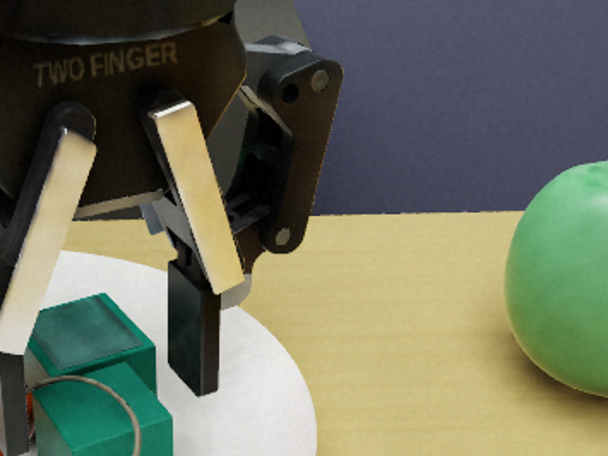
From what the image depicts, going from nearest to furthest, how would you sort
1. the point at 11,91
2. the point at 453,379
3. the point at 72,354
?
the point at 11,91
the point at 72,354
the point at 453,379

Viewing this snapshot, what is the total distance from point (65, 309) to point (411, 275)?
157 mm

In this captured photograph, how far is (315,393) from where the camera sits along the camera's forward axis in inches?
14.84

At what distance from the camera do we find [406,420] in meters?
0.365

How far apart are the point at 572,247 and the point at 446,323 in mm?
81

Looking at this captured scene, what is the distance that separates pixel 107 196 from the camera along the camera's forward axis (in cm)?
27.6

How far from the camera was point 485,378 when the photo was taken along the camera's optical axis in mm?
390

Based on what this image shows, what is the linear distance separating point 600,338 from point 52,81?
19.7 cm

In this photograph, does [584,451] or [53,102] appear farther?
[584,451]

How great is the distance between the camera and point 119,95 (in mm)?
265

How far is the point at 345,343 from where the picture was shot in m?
0.406

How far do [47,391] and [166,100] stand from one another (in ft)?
0.355

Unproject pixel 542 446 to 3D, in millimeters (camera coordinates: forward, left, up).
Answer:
(356, -76, -70)

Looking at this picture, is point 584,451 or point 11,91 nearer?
point 11,91

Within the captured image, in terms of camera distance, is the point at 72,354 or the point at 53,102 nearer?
the point at 53,102

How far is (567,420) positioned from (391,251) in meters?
0.129

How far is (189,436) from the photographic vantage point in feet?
1.132

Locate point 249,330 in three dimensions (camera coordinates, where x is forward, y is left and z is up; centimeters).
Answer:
(37.9, 1.9, -3.6)

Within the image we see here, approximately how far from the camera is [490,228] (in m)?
0.498

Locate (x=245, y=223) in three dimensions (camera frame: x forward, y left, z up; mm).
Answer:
(312, 17, 1)

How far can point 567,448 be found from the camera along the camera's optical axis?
356 mm

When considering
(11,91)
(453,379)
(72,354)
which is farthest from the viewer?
(453,379)

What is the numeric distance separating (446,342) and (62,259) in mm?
151
